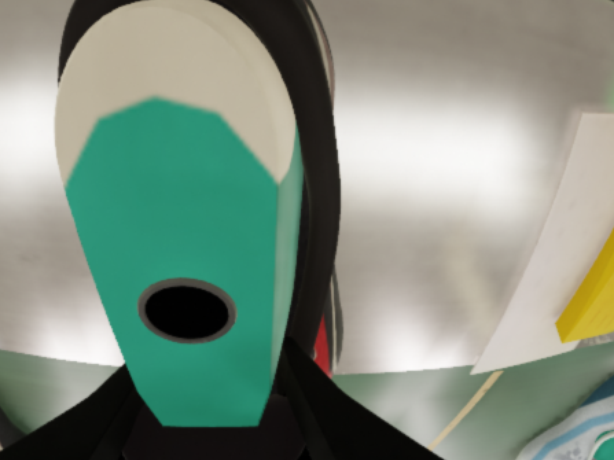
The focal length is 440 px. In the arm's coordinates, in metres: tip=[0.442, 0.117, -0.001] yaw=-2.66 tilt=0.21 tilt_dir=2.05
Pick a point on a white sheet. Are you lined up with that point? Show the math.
White sheet: pixel (588, 206)
Spot straight below the gripper: (219, 315)
Error right in the image ≈ 0.185 m
Error up in the image ≈ -0.003 m
Image right, in the arm's axes = (cos(yaw), sin(yaw)) = (cos(-2.66), sin(-2.66)) = (-0.886, -0.463)
Image up, in the arm's axes = (-sin(yaw), cos(yaw)) = (0.463, -0.886)
Move = error right × image right + error up × image up = 0.185 × (-0.886, -0.463) + (-0.003) × (0.463, -0.886) = (-0.165, -0.083) m
Target = tip + move = (0.442, 0.117) + (-0.165, -0.083) = (0.277, 0.034) m
Length of the move = √((-0.165)² + (-0.083)²) = 0.185 m
Lined up (within 0.02 m)? 0.185 ≥ 0.02, so no
